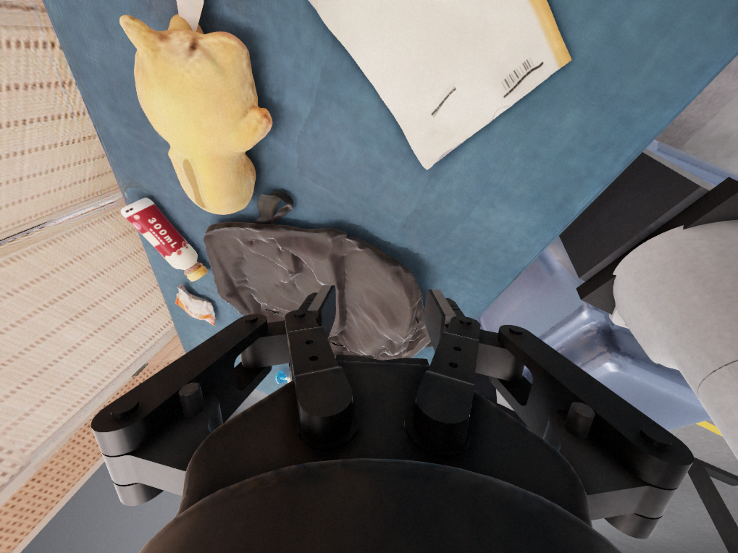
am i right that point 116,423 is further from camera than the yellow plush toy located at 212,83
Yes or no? no
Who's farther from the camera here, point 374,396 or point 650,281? point 650,281
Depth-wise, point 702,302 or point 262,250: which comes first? point 702,302
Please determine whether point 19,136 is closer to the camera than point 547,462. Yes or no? no
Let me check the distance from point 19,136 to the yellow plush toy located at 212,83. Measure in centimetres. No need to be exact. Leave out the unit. 47
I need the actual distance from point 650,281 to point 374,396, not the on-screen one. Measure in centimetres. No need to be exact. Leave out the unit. 36
